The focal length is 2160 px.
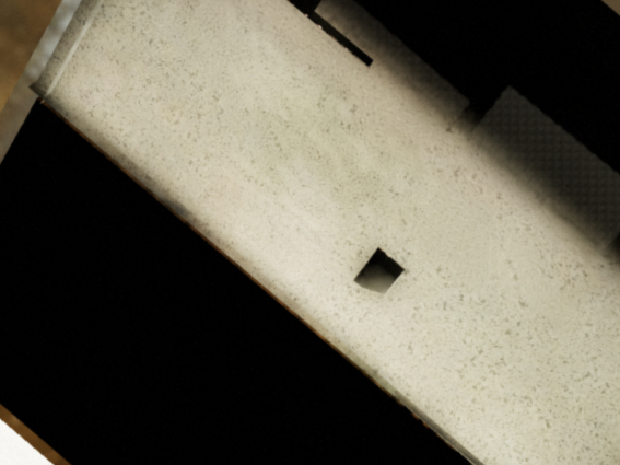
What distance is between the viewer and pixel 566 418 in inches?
165.11

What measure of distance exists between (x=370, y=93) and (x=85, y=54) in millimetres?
650

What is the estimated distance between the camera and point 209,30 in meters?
4.168

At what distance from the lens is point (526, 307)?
13.486 ft

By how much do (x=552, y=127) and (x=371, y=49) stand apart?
14.78 inches

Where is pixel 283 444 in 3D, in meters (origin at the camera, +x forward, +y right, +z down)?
(4.618, -0.056, 0.453)

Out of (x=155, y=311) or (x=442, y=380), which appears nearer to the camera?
(x=442, y=380)

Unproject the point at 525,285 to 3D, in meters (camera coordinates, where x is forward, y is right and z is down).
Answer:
(4.085, 0.408, 0.099)

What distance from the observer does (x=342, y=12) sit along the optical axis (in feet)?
13.091

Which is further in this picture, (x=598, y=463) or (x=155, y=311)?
(x=155, y=311)

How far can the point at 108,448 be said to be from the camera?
4894 millimetres

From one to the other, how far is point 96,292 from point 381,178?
2.729ft

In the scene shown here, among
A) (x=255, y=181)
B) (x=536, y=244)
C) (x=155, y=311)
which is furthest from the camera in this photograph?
(x=155, y=311)

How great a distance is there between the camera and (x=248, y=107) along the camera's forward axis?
13.820 feet

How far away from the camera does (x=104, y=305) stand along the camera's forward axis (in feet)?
15.337

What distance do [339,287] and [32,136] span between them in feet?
2.435

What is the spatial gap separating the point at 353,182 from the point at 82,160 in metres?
0.645

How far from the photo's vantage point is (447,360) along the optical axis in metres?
4.272

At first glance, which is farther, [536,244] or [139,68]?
[139,68]

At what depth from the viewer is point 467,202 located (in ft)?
13.317

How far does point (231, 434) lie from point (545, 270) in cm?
95.4

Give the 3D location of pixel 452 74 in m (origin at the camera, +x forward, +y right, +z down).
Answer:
(3.935, 0.259, -0.287)

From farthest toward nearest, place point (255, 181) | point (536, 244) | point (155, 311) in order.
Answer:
point (155, 311), point (255, 181), point (536, 244)
